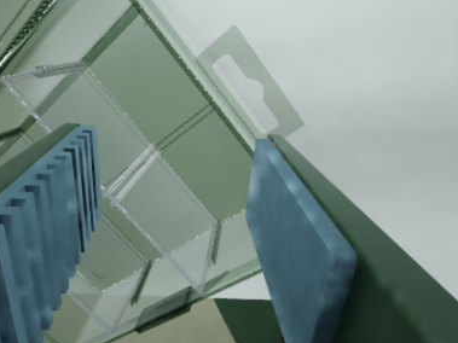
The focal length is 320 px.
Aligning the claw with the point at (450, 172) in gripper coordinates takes 4.8 inches to the right and 1.0 inches down.
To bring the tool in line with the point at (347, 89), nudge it right.
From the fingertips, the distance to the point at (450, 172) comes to 5.3 inches.
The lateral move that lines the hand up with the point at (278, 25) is 1.6 inches to the right.
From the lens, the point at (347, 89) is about 5.5 inches away.
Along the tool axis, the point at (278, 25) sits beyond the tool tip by 2.7 inches.
